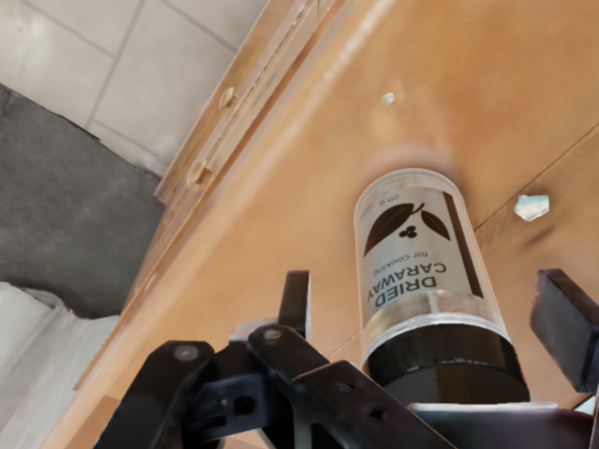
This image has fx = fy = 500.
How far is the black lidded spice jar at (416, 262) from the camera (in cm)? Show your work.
Real size ≈ 4.0 cm
Endpoints: (357, 273), (480, 252)
Size in pixels = √((480 − 357)² + (273 − 252)²) = 125 px
Distance from the camera = focal length × real size ÷ size in pixels = 500 × 4.0 ÷ 125 = 16.0 cm
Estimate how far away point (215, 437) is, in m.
0.114
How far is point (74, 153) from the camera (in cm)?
112.8
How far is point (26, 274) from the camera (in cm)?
136.8
